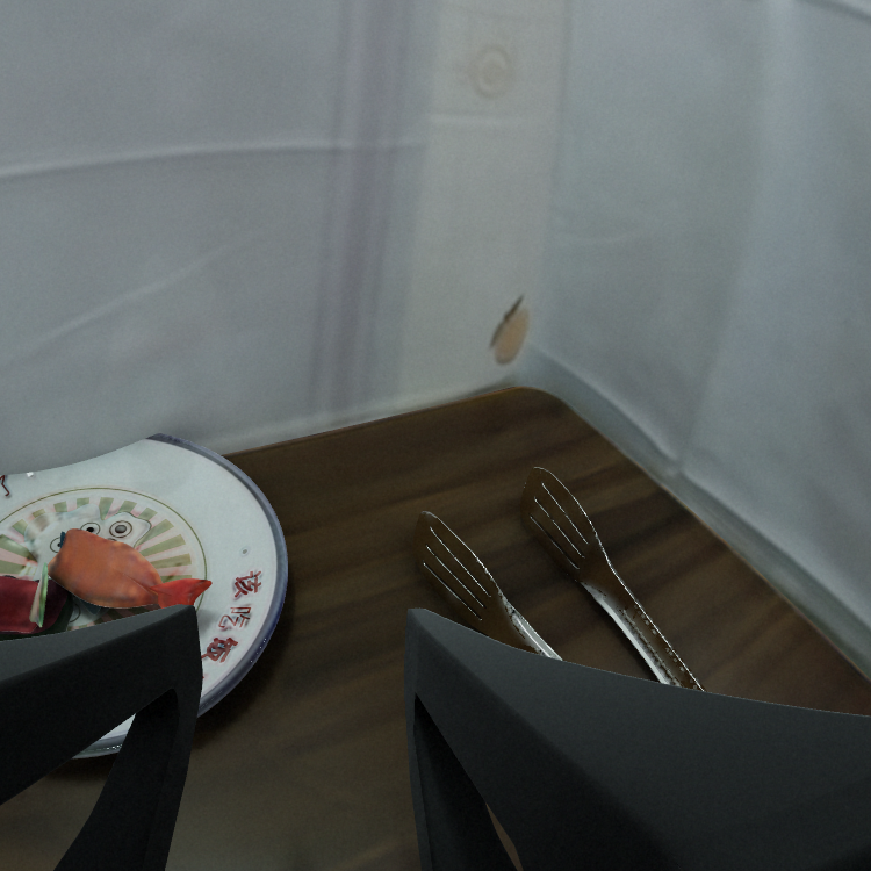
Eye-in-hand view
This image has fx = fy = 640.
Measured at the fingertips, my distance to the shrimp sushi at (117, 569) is one hundred seventy-nine millimetres.
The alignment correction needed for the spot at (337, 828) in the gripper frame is three millimetres to the right and one hundred thirty-two millimetres down.
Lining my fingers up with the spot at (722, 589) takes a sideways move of two hundred millimetres to the right.
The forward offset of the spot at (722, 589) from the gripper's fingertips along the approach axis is one hundred seventy-six millimetres.
